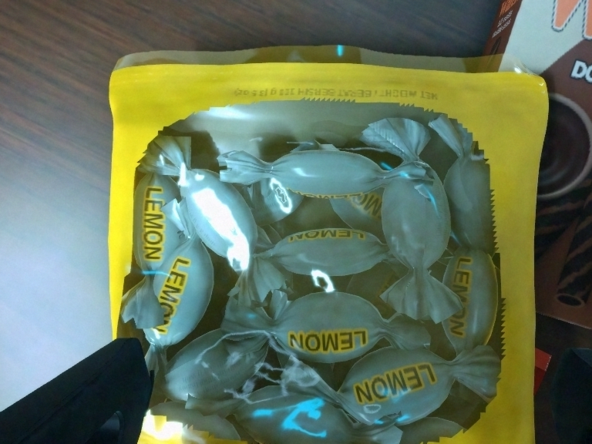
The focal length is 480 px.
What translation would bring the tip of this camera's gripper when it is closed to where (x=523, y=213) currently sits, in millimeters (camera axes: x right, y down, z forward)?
(42, -30, 15)

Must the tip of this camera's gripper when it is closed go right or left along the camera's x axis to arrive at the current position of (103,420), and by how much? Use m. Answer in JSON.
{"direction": "left", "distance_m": 0.041}

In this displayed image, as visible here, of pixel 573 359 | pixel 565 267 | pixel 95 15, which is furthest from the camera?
pixel 95 15

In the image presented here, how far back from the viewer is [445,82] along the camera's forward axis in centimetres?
12.1

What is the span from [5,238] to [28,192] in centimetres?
1.8

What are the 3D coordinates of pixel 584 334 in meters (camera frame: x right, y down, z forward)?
(0.092, 0.036, 0.153)

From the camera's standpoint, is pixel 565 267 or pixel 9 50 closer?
pixel 565 267

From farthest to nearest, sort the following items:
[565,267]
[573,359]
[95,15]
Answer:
[95,15] → [565,267] → [573,359]

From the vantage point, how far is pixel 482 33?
14.7 cm

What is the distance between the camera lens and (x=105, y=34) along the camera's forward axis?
0.505ft

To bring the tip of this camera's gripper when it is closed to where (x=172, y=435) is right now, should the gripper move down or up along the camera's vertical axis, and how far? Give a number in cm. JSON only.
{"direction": "down", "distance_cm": 1.9}

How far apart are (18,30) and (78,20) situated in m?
0.02

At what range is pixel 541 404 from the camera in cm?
15.6

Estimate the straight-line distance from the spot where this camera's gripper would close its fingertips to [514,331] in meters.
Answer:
0.04

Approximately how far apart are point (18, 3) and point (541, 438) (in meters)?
0.22

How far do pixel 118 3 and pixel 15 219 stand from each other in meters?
0.08

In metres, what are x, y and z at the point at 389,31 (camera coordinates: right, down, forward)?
(0.029, -0.059, 0.148)

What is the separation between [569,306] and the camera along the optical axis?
0.423 ft

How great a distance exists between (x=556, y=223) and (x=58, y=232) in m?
0.15

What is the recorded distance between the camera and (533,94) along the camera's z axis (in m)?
0.12

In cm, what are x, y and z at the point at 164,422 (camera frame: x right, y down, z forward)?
(-2.9, 4.4, 10.5)

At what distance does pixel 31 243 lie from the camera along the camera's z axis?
162mm

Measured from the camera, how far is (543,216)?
0.13 m

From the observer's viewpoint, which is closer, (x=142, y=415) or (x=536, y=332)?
(x=142, y=415)

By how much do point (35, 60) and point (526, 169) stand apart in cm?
15.1

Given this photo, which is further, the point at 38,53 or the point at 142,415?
the point at 38,53

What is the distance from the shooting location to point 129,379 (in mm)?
89
